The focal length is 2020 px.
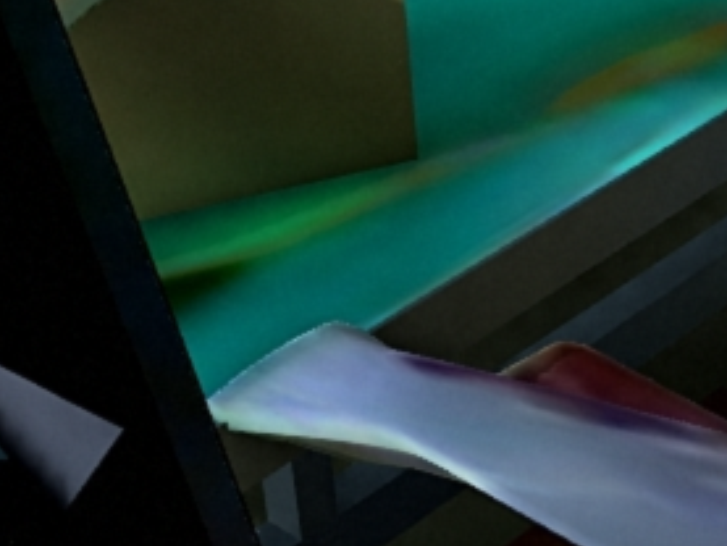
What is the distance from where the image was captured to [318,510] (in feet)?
5.242

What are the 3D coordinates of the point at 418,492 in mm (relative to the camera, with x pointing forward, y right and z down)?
(1683, 46, 183)

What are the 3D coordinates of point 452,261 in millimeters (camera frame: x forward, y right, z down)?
(936, 41, -5)

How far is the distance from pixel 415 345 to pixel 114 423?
1.224 feet

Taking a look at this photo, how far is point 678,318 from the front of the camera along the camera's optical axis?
1.883m

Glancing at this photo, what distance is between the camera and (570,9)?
1.160 m

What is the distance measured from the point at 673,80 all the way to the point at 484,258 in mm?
199

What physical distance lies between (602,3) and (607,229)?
215 mm

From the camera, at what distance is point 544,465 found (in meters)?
0.876

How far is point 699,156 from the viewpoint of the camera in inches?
40.61

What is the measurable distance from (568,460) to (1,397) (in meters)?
0.351

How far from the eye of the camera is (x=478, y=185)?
3.263 feet

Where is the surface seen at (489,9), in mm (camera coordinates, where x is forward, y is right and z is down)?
(1170, 73, -153)

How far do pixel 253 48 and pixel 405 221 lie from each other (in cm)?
11.0

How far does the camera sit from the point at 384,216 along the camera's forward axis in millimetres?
976

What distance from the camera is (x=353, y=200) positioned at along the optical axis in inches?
39.07

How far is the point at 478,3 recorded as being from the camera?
3.863 feet
